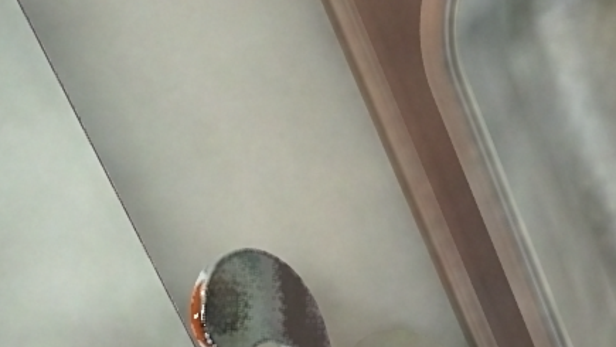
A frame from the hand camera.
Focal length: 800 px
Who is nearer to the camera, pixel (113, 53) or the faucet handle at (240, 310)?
the faucet handle at (240, 310)
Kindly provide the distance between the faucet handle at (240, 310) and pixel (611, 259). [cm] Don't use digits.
twenty-one centimetres
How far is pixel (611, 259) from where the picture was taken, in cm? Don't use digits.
thirty-six centimetres
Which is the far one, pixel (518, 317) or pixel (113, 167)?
pixel (113, 167)
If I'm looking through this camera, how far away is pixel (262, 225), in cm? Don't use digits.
thirty-two centimetres
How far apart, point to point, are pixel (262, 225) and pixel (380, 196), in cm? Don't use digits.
five centimetres
